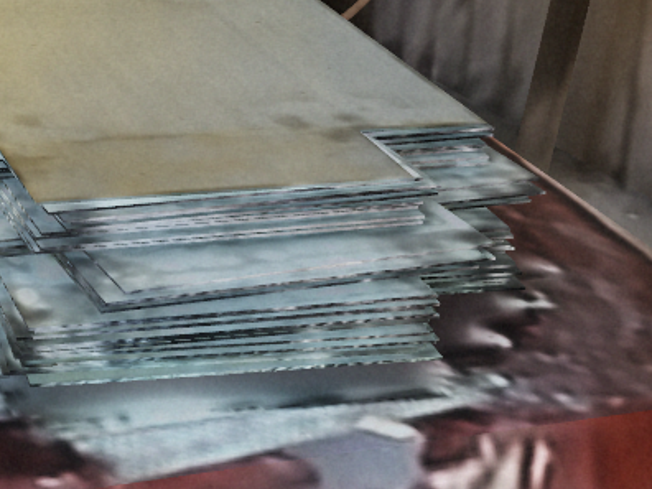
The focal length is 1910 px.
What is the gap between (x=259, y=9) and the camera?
738 millimetres

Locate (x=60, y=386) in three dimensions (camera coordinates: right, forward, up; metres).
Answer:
(-0.075, 0.539, -0.040)

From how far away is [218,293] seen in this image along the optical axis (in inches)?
21.09

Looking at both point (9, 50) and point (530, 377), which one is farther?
point (9, 50)

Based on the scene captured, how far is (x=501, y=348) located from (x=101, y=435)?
0.457 ft

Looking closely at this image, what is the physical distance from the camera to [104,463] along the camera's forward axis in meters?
0.502

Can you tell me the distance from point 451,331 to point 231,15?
18.7 cm

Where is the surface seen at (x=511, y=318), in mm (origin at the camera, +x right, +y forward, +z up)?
(59, 612, -24)

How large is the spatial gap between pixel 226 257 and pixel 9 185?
7.1 centimetres

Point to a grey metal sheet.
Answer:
[93,104]

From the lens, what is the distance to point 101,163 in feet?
1.859

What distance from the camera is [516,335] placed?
1.973 ft

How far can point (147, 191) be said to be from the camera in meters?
0.549

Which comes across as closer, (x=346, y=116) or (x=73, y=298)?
(x=73, y=298)

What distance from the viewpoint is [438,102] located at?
649 millimetres

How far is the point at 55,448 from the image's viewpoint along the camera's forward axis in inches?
19.92

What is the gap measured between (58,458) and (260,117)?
160 mm
